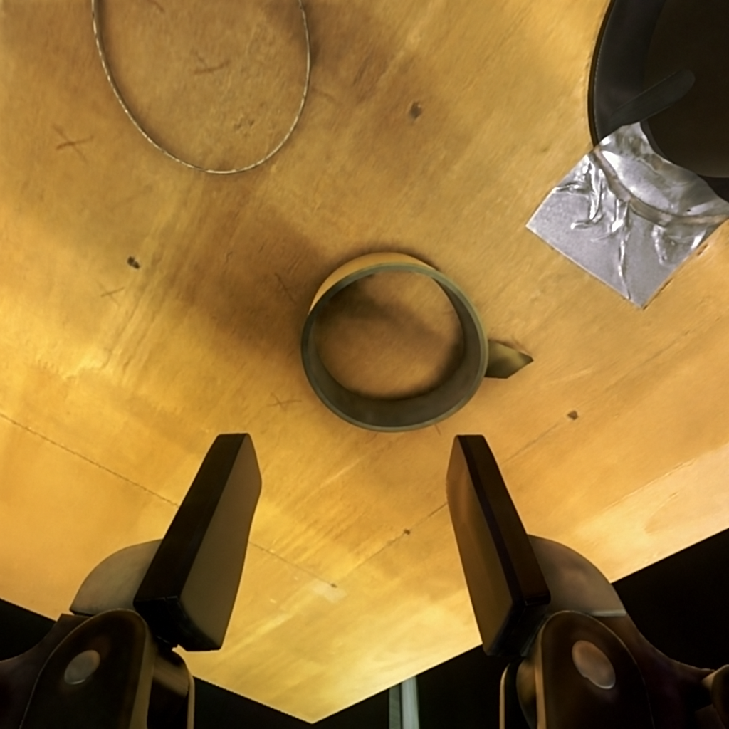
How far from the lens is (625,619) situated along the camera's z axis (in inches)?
2.04

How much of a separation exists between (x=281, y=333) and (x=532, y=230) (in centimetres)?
12.7

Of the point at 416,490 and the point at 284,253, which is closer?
the point at 284,253

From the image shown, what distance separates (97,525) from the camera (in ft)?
0.818

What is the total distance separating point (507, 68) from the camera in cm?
12.2

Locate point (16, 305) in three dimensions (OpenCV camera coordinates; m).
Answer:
(-0.181, -0.031, 0.173)

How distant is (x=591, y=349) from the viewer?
169 mm

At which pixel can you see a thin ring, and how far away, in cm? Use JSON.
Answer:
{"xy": [103, 56], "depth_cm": 12.5}

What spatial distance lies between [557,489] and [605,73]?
20.8 centimetres

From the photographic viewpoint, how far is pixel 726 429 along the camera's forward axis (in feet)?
0.610

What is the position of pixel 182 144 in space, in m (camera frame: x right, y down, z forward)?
(-0.075, -0.091, 0.138)

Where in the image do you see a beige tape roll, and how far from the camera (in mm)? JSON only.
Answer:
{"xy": [411, 418], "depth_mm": 168}

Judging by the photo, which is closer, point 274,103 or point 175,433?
point 274,103

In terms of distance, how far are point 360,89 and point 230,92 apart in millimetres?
51

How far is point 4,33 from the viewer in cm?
12.5

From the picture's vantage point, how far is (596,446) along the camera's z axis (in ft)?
0.640

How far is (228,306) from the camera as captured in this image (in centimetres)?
16.8

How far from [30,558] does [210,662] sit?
19.5cm

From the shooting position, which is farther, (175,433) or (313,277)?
(175,433)
